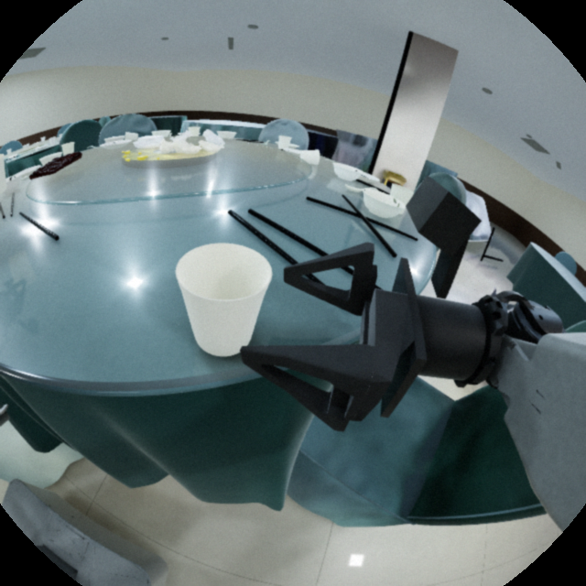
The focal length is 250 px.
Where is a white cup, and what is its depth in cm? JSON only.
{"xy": [230, 305], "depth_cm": 14.6}
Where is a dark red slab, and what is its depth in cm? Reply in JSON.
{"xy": [48, 168], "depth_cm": 43.5}
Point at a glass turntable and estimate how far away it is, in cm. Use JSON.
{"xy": [73, 183], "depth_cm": 37.3}
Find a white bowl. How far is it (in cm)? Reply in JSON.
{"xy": [385, 210], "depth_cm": 52.9}
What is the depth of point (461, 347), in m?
0.129
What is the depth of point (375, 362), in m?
0.106
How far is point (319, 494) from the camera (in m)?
0.480
